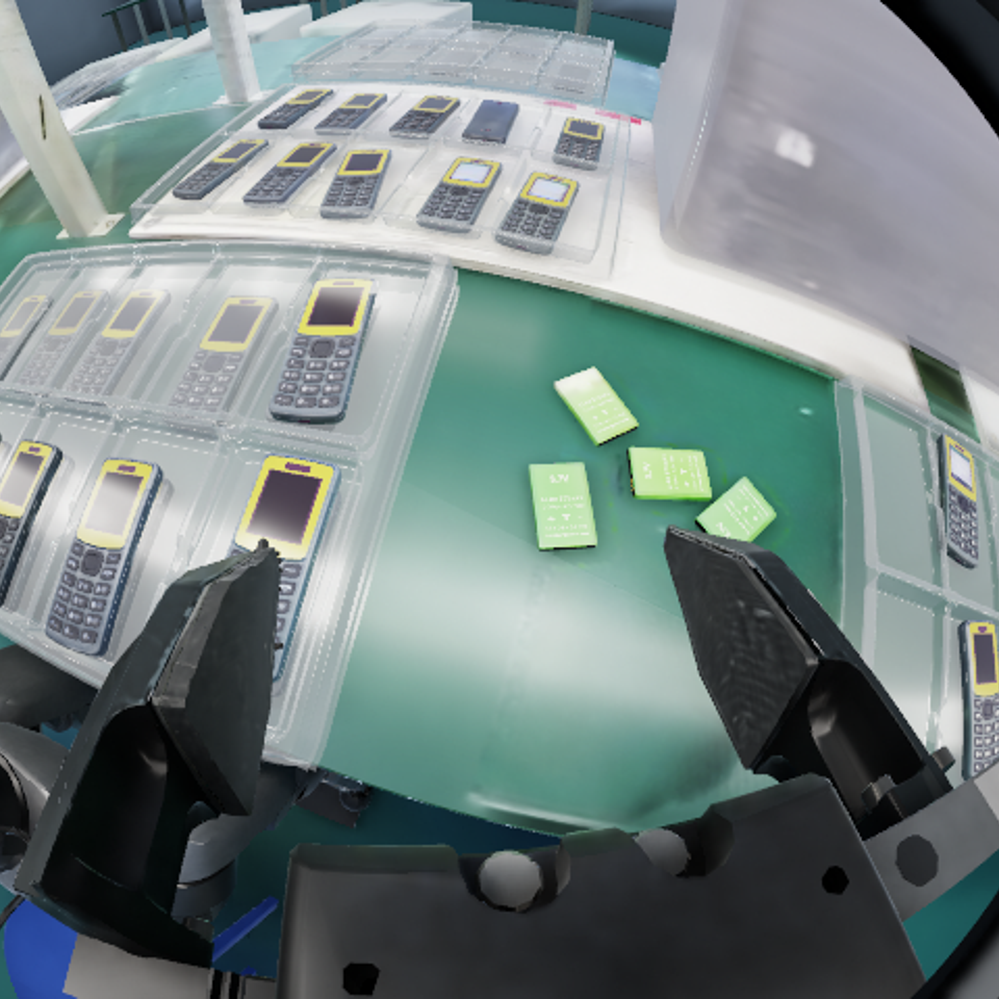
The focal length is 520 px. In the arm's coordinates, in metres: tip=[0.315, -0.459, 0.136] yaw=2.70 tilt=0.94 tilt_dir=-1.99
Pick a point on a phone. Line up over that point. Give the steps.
Phone: pixel (954, 510)
Spot straight below the gripper: (461, 660)
Gap right in the image ≈ 0.402 m
Gap up in the image ≈ 0.054 m
Image right, in the arm's axes = (cos(yaw), sin(yaw)) = (cos(2.70), sin(2.70)) = (-0.904, 0.427)
Image up, in the arm's axes = (-sin(yaw), cos(yaw)) = (-0.427, -0.904)
Move = gap right × image right + gap up × image up = 0.402 × (-0.904, 0.427) + 0.054 × (-0.427, -0.904) = (-0.386, 0.123) m
Target = tip + move = (0.315, -0.459) + (-0.386, 0.123) = (-0.071, -0.336) m
Length of the move = √((-0.386)² + 0.123²) = 0.405 m
Lined up before the move (within 0.02 m)? 0.405 ≥ 0.02, so no
